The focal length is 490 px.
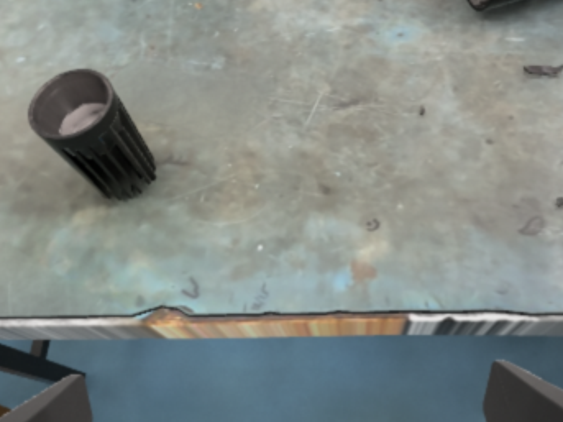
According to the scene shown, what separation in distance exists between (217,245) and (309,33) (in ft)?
0.598

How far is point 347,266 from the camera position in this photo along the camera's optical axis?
286 mm

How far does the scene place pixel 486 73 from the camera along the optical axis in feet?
1.105

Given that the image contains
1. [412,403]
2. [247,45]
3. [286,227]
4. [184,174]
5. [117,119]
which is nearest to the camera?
[117,119]

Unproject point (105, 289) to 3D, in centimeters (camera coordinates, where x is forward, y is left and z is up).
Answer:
(30.0, 10.8, -4.9)

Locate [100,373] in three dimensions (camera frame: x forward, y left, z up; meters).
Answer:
(1.144, 0.428, -0.386)

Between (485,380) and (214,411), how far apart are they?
0.587 metres

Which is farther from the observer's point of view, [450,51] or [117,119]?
[450,51]

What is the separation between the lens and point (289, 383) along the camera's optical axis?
1.074 metres

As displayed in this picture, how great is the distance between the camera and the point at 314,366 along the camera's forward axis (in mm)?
1084

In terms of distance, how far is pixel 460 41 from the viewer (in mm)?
353

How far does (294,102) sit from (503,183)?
147 mm

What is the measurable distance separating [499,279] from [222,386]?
0.932 metres

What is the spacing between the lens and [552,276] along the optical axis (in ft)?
0.874

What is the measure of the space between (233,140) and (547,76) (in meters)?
0.213

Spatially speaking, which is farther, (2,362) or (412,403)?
(412,403)

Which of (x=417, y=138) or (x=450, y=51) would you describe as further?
(x=450, y=51)

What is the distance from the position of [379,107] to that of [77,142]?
19.3 cm

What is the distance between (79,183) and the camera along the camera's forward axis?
34.2 centimetres

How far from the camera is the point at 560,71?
32.6 centimetres

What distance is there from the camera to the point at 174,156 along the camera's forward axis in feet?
1.118

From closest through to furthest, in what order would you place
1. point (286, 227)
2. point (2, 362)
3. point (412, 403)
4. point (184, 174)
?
point (286, 227) → point (184, 174) → point (2, 362) → point (412, 403)

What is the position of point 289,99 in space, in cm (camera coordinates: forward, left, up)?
(35.0, -0.6, 7.9)
